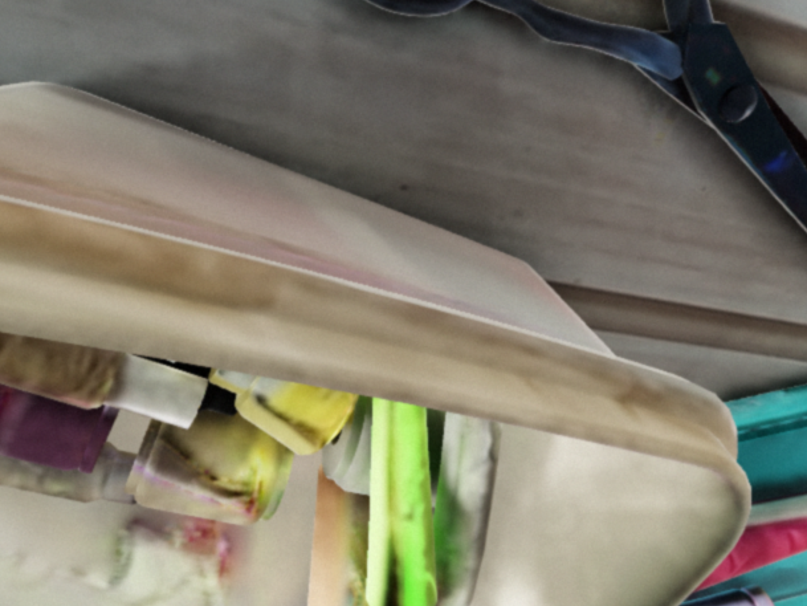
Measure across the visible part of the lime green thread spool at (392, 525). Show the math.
Actual span ≈ 1.0 cm
Edge pixels: (370, 525), (433, 525)
Apparent span = 433 - 370 = 63 px
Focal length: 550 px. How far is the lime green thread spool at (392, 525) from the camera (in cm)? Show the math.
Depth = focal length × actual span / apparent span = 550 × 1.0 / 63 = 8.7 cm
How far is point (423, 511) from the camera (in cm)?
8.8
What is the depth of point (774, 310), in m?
0.124
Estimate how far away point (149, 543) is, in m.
0.111
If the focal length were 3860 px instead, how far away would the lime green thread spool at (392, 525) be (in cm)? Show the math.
Depth = focal length × actual span / apparent span = 3860 × 1.0 / 63 = 61.3 cm
